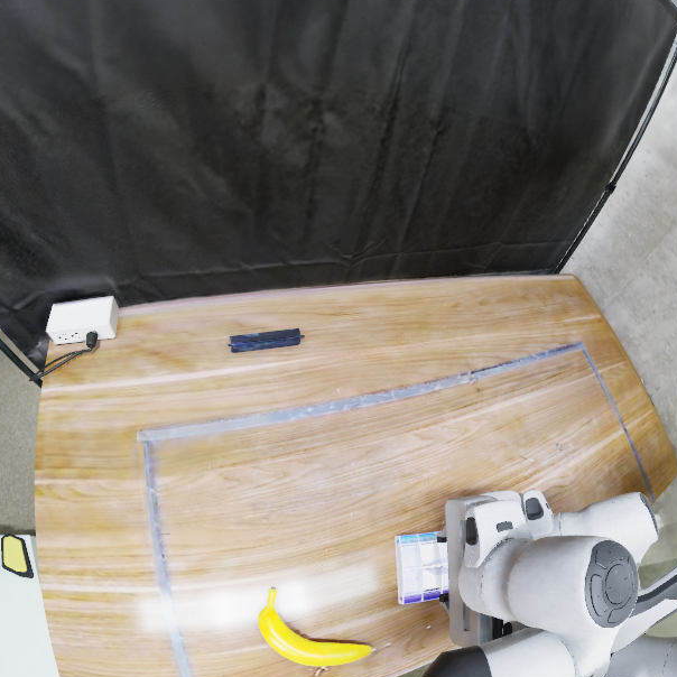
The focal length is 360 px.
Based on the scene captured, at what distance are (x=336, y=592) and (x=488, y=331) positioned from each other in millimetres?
622

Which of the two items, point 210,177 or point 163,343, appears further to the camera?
point 163,343

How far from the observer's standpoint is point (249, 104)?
0.384 m

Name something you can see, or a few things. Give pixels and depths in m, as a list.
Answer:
- white power outlet box [68,317]: 0.533 m
- small dark bar [247,344]: 0.619 m
- yellow banana [322,656]: 0.346 m

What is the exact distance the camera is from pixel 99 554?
0.380m

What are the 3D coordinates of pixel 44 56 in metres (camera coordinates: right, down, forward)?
(-0.332, -0.318, 0.213)

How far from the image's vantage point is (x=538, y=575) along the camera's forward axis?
20.5 centimetres

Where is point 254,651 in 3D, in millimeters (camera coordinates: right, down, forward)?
(-114, 439, 356)

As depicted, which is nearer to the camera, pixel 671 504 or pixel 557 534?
pixel 557 534

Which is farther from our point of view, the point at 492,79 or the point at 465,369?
the point at 465,369

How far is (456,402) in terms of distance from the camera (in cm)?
65.2

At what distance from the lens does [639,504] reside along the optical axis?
0.967 feet

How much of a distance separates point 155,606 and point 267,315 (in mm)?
548

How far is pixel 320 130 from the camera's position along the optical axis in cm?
46.3

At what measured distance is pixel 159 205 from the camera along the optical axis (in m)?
0.462

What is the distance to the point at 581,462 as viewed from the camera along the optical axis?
2.044 ft

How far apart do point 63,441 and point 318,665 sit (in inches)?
20.60

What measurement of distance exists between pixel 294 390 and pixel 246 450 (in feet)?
0.436
